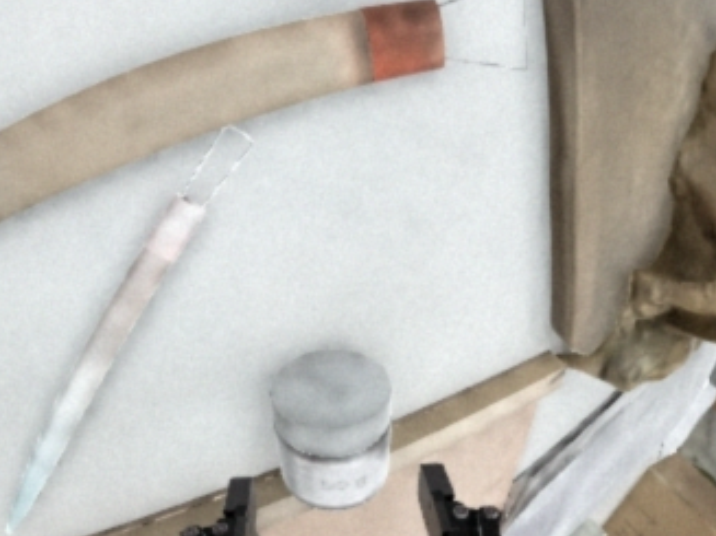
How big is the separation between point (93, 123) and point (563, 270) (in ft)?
0.78

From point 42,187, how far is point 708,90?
328 millimetres

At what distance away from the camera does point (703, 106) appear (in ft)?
0.79

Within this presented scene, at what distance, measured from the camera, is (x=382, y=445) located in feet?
0.63

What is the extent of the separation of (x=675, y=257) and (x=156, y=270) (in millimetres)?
279

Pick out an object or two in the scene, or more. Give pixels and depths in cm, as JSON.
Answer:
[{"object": "small jar", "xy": [351, 478], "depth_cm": 18.8}]

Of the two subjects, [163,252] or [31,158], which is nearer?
[31,158]

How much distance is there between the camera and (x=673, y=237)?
26.9 centimetres

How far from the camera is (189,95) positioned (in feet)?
0.45

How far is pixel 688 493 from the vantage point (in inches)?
26.54

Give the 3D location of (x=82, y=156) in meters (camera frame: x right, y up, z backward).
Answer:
(-0.078, 0.035, -0.126)

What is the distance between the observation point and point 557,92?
0.21 meters

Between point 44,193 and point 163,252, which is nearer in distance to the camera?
point 44,193

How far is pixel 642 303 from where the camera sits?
26.7 cm

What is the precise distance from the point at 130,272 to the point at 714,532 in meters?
0.90

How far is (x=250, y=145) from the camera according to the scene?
0.517 ft

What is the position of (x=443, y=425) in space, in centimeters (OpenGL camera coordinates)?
(4.9, -8.7, -26.4)

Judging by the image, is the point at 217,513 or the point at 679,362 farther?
the point at 679,362
